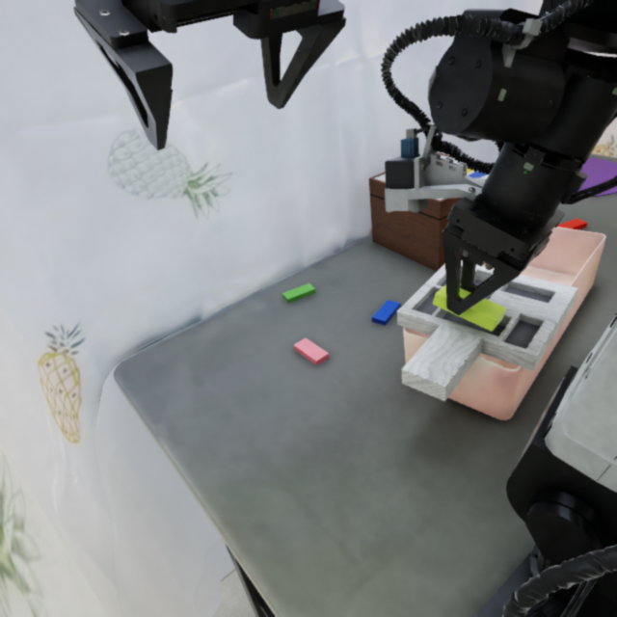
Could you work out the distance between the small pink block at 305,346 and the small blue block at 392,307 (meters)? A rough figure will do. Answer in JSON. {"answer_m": 0.13}
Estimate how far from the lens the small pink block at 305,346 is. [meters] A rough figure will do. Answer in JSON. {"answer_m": 0.57}
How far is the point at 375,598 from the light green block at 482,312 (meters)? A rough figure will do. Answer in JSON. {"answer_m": 0.24}
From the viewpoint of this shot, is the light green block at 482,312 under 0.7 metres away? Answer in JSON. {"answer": true}
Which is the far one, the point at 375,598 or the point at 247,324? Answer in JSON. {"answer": "point at 247,324"}
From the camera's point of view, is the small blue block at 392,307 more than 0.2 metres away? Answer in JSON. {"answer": true}
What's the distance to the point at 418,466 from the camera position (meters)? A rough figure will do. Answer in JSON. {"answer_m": 0.43}
